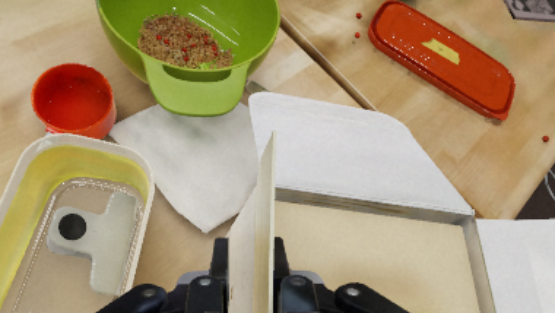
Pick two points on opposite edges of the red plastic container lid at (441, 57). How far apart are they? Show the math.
True size: about 24.5 cm
Edge pixels: (374, 15), (512, 102)
Apparent size = sqrt((512 - 374)^2 + (102 - 15)^2) = 163 px
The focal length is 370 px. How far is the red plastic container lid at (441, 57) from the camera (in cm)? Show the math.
Distance = focal length * true size / apparent size = 370 * 24.5 / 163 = 55.6 cm
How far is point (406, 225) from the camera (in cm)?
25.1
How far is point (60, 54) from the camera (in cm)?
41.1
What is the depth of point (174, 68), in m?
0.33
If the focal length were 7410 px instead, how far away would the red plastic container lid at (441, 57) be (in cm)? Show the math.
Distance = focal length * true size / apparent size = 7410 * 24.5 / 163 = 1113.8 cm
